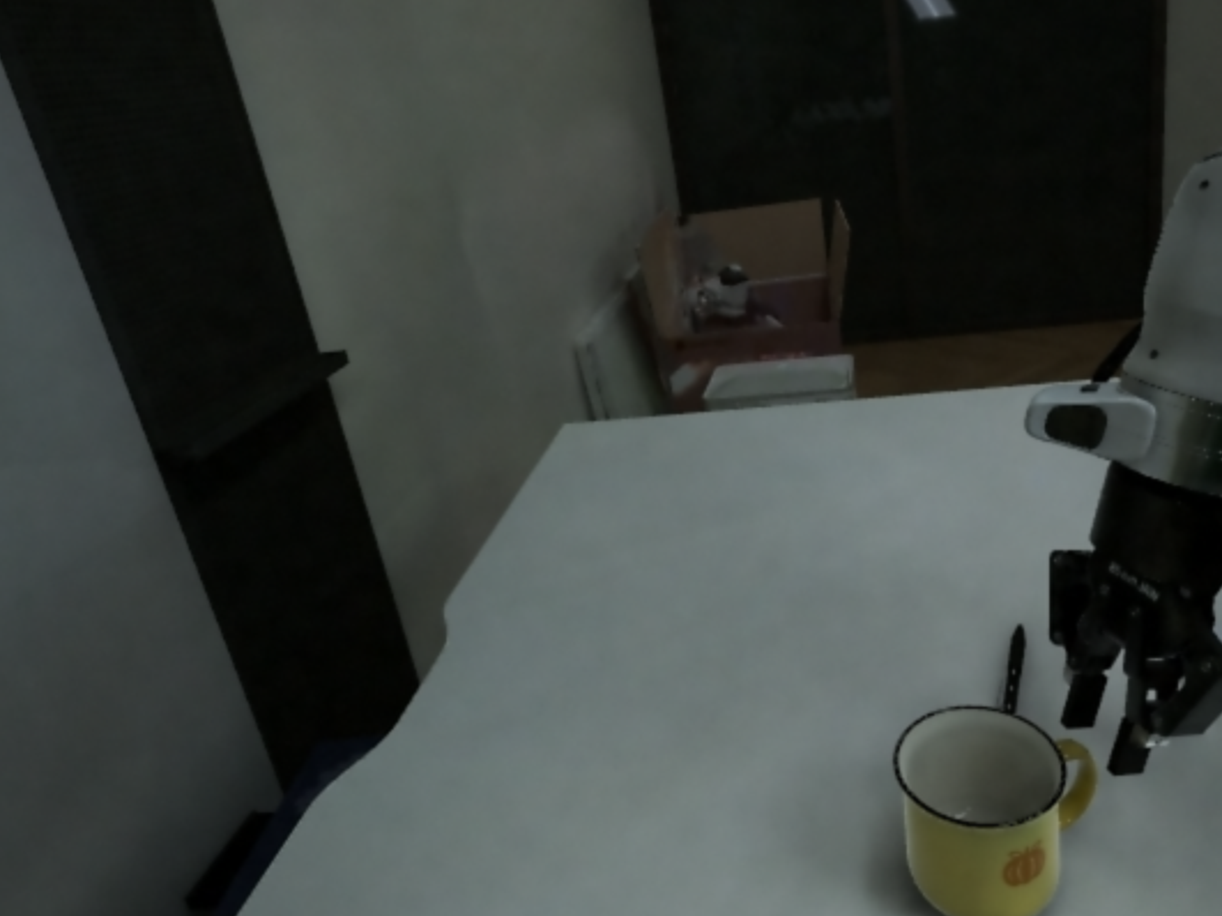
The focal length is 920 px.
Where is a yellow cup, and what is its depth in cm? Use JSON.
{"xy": [958, 813], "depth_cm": 59.3}
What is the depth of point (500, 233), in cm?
189.8
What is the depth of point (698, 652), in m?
0.806
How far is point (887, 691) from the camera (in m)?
0.728
